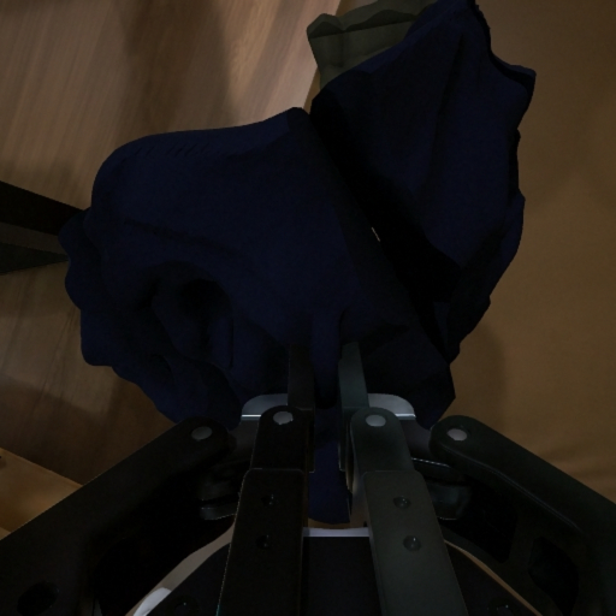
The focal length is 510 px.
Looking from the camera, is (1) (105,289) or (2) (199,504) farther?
(1) (105,289)

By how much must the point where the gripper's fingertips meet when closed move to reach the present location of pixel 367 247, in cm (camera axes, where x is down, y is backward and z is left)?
(-4.1, -1.2, -1.6)

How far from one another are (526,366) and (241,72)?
2.635 ft

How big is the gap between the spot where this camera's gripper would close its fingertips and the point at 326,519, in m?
0.110

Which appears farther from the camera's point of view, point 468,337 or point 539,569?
point 468,337

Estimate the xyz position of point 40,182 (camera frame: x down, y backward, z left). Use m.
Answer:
(-0.265, -1.078, 0.565)

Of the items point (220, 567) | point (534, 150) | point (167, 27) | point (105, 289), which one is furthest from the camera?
point (167, 27)

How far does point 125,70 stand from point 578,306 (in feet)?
3.185

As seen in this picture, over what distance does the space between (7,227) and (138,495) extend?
755 mm

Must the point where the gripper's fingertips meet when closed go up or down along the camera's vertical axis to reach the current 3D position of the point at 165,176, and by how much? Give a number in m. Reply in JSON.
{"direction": "up", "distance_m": 0.059}

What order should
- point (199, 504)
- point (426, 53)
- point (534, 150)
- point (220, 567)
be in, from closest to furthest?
1. point (220, 567)
2. point (199, 504)
3. point (426, 53)
4. point (534, 150)

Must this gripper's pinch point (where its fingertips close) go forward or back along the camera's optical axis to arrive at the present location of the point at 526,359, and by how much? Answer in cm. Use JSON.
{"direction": "forward", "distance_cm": 34.5}

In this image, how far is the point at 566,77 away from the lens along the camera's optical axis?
496 millimetres

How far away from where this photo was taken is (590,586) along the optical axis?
3.34 inches

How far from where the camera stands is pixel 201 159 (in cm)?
14.7

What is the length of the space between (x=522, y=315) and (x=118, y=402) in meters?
0.834

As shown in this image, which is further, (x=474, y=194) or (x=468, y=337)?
(x=468, y=337)

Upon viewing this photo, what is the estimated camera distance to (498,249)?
0.774ft

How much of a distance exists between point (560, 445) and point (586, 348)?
0.104 meters

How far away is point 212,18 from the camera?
102.0 centimetres

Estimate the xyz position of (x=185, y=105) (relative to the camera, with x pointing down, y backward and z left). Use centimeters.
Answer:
(-40.8, -102.9, 24.6)

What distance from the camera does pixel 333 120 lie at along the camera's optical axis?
168mm

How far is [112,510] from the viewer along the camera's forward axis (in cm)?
9.5

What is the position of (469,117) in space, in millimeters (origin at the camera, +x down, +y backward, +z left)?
(-66, -177, -56)

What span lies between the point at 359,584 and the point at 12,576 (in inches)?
2.21

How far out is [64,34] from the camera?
1.069 m

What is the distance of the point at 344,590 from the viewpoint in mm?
83
